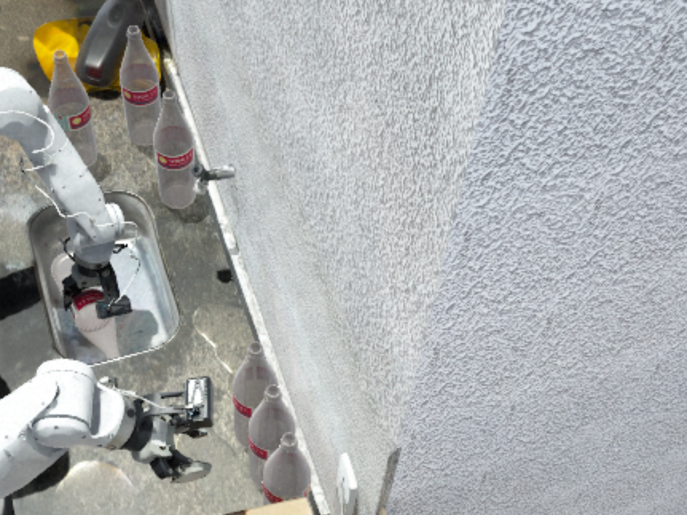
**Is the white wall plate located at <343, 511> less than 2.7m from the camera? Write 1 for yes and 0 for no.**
1

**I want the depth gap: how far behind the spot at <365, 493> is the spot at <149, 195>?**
0.79m.

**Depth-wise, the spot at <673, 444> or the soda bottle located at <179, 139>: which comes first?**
The spot at <673, 444> is closest.

